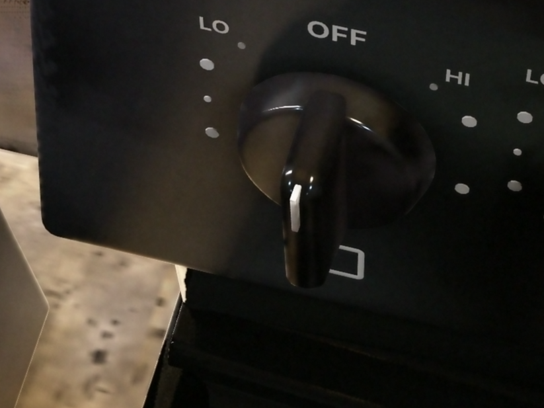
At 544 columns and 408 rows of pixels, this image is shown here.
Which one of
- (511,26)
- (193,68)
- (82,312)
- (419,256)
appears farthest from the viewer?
(82,312)

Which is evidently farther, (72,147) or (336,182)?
(72,147)

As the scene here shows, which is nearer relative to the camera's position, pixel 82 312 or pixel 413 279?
pixel 413 279

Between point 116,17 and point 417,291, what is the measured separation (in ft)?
0.360

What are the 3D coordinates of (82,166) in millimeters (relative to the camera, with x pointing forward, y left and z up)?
(472, 47, 9)

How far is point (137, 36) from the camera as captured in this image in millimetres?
422

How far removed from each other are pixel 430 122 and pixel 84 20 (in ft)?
0.265

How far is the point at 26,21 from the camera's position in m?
0.639

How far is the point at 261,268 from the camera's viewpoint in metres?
0.486

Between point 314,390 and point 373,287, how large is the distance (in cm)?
15.1

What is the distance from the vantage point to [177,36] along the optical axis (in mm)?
418

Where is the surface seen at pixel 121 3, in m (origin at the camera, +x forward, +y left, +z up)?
(0.414, 0.033, 0.044)

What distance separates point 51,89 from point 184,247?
63 mm

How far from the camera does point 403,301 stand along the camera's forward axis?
18.87 inches

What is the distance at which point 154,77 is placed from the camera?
433mm

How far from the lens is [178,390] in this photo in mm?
632

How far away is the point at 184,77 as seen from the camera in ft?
1.408
